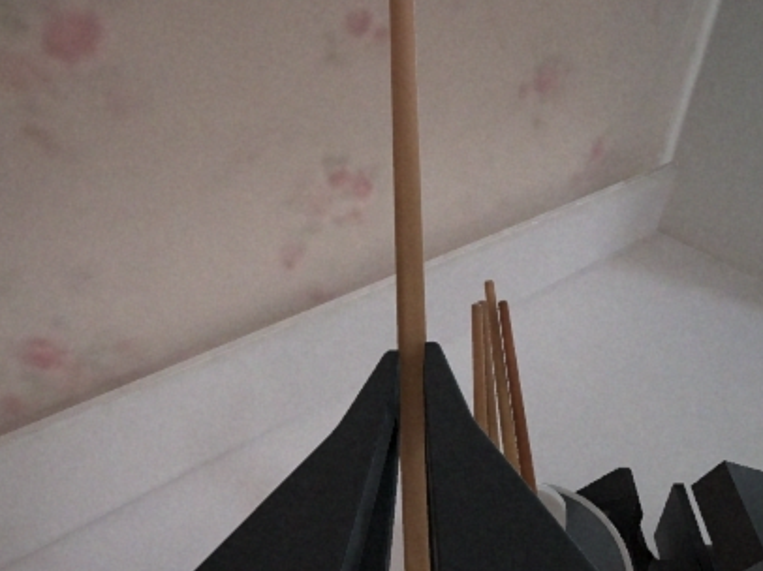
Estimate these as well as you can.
Does the brown chopstick seen at (x=480, y=385) lie closer than 5.1 centimetres to the tips of the claw?
no
